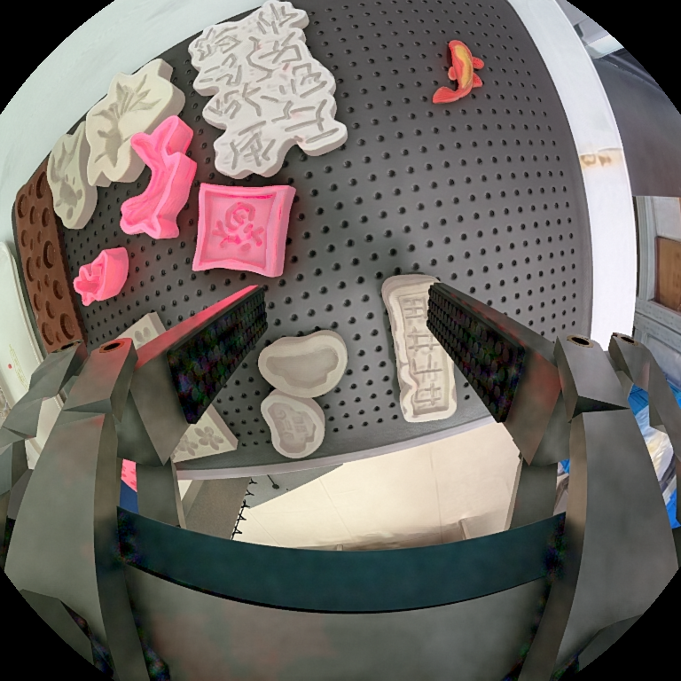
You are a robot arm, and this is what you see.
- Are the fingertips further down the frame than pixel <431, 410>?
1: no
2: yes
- 1: no
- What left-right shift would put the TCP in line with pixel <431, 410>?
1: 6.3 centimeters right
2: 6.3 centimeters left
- 1: 6.3 centimeters right
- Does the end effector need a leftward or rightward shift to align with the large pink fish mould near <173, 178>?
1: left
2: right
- 1: left
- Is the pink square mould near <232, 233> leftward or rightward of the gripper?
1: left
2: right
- 1: left
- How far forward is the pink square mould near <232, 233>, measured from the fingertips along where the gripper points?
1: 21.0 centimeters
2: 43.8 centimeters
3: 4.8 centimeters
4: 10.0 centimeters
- 3: 4.8 centimeters
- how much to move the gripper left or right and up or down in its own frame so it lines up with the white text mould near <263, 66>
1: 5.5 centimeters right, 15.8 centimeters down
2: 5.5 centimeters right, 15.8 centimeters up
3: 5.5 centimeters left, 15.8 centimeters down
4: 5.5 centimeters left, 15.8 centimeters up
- 4: 5.5 centimeters left, 15.8 centimeters up
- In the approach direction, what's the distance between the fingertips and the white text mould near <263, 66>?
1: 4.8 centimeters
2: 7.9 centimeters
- 1: 4.8 centimeters
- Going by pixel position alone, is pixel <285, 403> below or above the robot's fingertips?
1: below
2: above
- 1: below
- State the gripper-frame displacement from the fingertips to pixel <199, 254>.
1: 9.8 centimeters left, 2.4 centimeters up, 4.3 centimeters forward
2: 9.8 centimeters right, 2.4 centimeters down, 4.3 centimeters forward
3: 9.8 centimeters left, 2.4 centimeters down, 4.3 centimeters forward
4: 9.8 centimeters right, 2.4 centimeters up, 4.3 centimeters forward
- 1: 9.8 centimeters left, 2.4 centimeters up, 4.3 centimeters forward
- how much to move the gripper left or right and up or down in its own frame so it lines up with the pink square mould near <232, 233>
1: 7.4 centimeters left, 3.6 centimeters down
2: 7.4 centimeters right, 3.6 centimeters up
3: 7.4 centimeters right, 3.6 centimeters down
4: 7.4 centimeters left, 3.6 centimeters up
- 4: 7.4 centimeters left, 3.6 centimeters up
